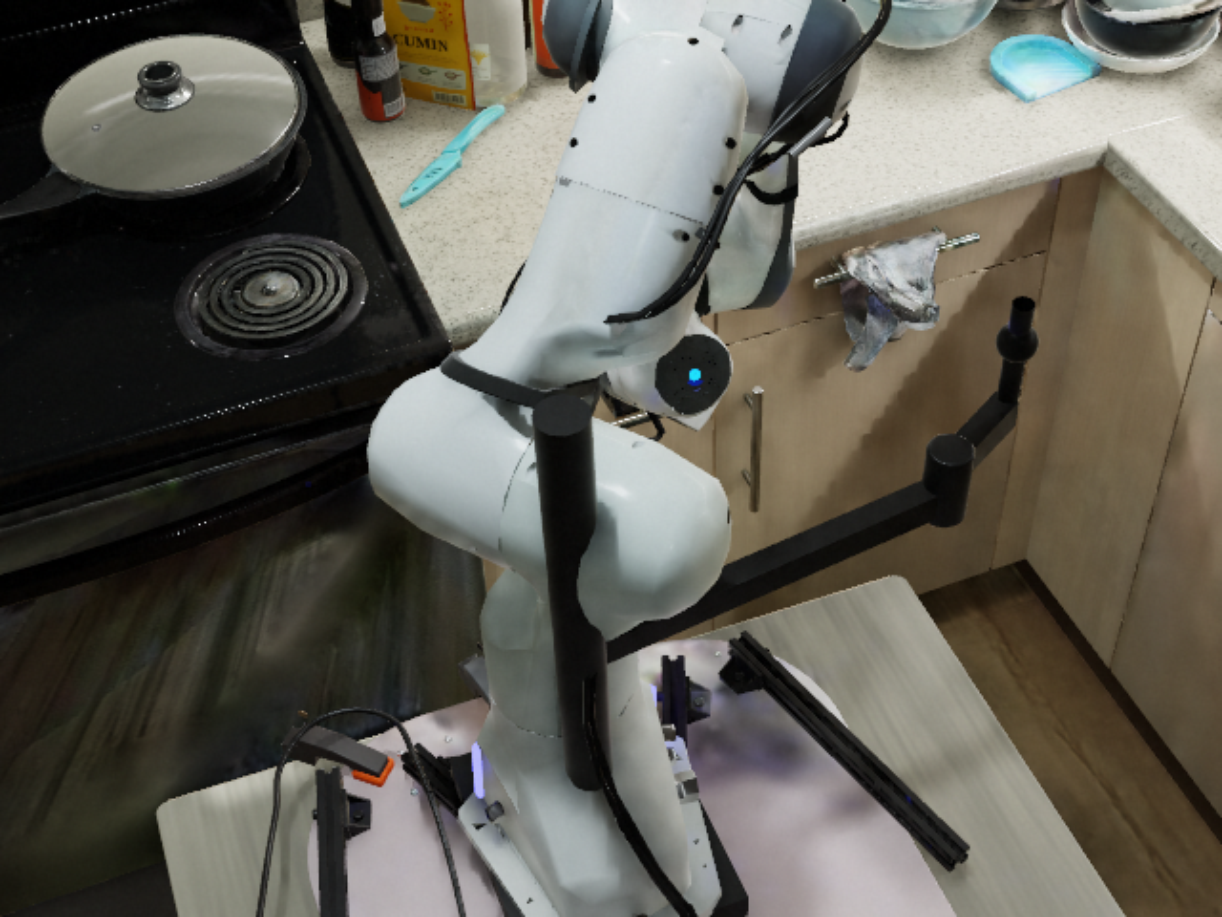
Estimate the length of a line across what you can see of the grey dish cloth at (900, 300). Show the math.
Actual size ≈ 10.3 cm
Endpoints: (842, 304), (933, 299)
Size in pixels = √((933 − 842)² + (304 − 299)²) = 91 px
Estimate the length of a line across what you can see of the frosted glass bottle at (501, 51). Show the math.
Actual size ≈ 6.5 cm
Endpoints: (469, 54), (524, 50)
Size in pixels = √((524 − 469)² + (54 − 50)²) = 55 px
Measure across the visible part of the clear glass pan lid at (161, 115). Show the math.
Actual size ≈ 26.5 cm
Endpoints: (40, 136), (297, 93)
Size in pixels = √((297 − 40)² + (136 − 93)²) = 261 px
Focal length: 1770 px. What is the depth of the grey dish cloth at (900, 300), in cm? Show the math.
Distance = focal length × actual size / size in pixels = 1770 × 10.3 / 91 = 200.3 cm
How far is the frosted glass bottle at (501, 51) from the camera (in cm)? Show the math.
Distance = focal length × actual size / size in pixels = 1770 × 6.5 / 55 = 209.2 cm
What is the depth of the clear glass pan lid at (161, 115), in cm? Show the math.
Distance = focal length × actual size / size in pixels = 1770 × 26.5 / 261 = 179.7 cm
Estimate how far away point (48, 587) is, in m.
1.59
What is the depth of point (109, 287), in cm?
176.3
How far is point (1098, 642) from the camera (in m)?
2.38
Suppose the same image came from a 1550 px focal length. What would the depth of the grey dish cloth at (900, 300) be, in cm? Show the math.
Distance = focal length × actual size / size in pixels = 1550 × 10.3 / 91 = 175.4 cm
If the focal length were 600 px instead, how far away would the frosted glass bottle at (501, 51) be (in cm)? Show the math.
Distance = focal length × actual size / size in pixels = 600 × 6.5 / 55 = 70.9 cm
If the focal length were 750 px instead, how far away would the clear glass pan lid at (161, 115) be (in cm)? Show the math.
Distance = focal length × actual size / size in pixels = 750 × 26.5 / 261 = 76.1 cm
